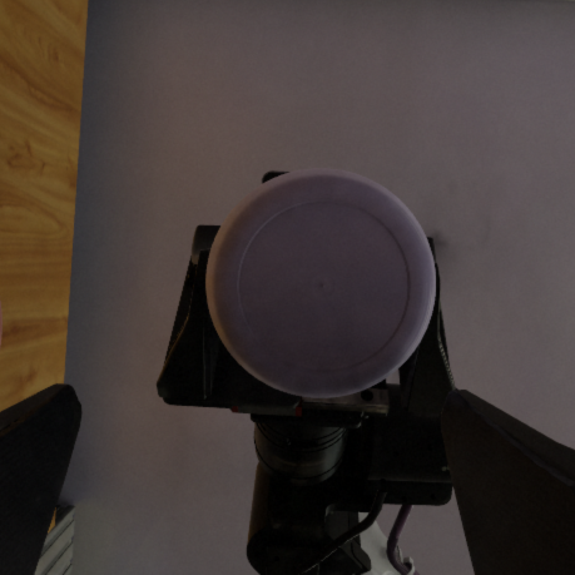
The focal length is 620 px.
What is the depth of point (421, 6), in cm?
82.8
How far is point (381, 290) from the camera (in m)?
0.149
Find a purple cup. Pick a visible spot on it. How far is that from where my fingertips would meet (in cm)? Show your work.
Where the fingertips would meet: at (260, 382), depth ≈ 14.0 cm
Purple cup: at (286, 288), depth ≈ 14.9 cm
Ahead = object depth - fingertip depth = 14.9 - 14.0 = 0.9 cm
Right of the fingertips ≈ 0.6 cm
Down from the fingertips ≈ -2.1 cm
Straight-line distance = √(ahead² + right² + down²) = √(0.9² + 0.6² + (-2.1)²) = 2.4 cm
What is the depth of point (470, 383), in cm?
83.3
